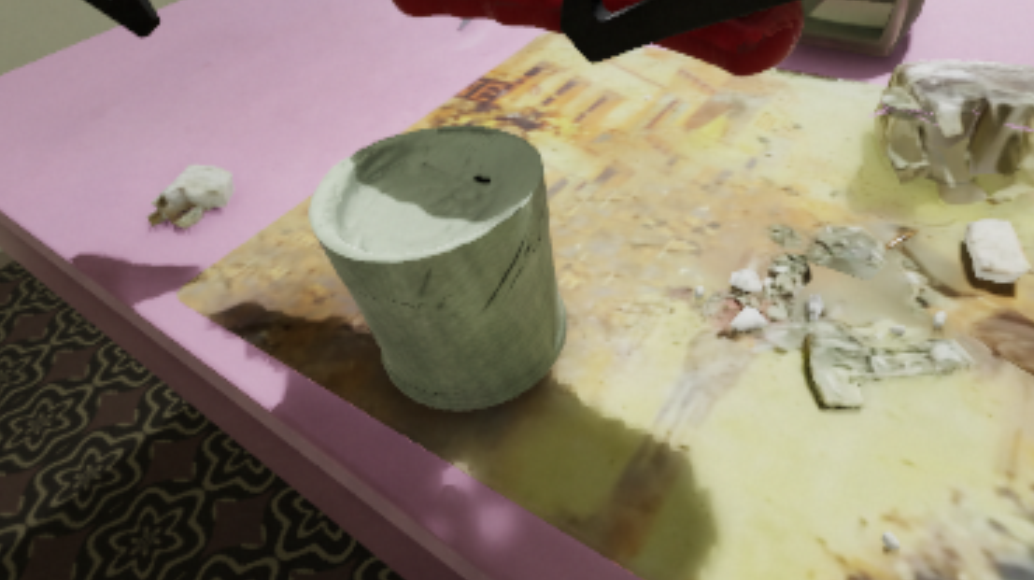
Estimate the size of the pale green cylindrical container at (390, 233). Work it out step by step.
Physical size ≈ 10.9 cm
Edges: (416, 129), (460, 411)
Size in pixels = √((460 - 416)² + (411 - 129)²) = 285 px
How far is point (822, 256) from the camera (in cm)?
28.2
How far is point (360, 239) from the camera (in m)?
0.211
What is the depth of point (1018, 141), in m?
0.296
